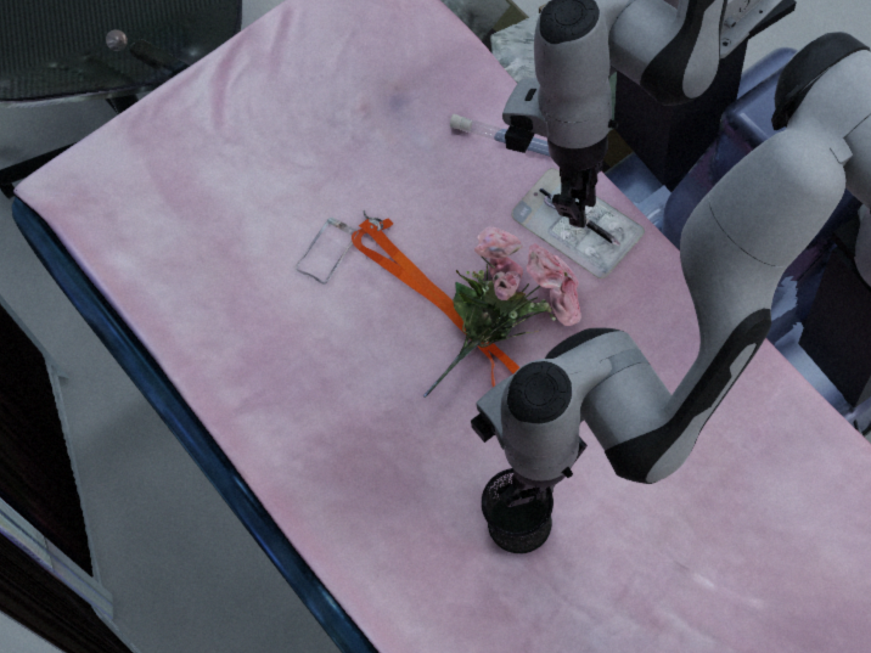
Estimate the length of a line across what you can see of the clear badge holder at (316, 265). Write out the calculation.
Real span ≈ 9.6 cm
Opposite edges: (309, 277), (344, 223)
Span in the image = √((344 - 309)² + (277 - 223)²) = 64 px
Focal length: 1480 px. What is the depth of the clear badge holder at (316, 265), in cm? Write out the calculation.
Depth = focal length × real span / span in the image = 1480 × 9.6 / 64 = 222.0 cm
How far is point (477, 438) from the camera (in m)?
2.003
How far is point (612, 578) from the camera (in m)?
1.929
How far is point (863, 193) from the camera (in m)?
1.468
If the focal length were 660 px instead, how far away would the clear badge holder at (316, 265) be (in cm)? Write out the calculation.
Depth = focal length × real span / span in the image = 660 × 9.6 / 64 = 99.0 cm
